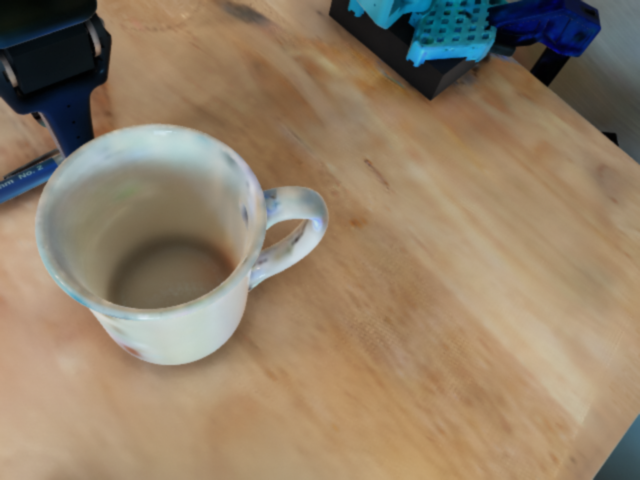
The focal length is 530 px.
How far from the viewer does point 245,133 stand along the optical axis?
33.3 centimetres

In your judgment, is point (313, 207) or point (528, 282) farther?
point (528, 282)

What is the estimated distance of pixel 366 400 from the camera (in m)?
0.273

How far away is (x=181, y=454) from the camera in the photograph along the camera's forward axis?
0.816 ft

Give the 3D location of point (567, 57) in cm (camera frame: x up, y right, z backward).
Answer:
(13.0, 17.7, -38.2)

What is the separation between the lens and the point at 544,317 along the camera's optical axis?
31.0 centimetres

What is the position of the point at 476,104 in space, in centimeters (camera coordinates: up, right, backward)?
(9.5, 11.0, -37.5)

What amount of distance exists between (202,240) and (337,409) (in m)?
0.112

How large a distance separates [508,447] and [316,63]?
0.266 m

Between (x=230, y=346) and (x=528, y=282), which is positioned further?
(x=528, y=282)

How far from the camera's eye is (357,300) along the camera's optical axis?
0.972 feet

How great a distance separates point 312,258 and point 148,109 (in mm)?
139

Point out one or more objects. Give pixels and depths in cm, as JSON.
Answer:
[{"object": "mug", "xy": [160, 296], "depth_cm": 27.3}]

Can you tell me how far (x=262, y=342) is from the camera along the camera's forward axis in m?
0.278

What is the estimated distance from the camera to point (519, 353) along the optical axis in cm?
29.8

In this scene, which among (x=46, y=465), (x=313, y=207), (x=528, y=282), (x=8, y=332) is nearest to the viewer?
(x=313, y=207)

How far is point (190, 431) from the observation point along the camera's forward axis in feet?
0.832
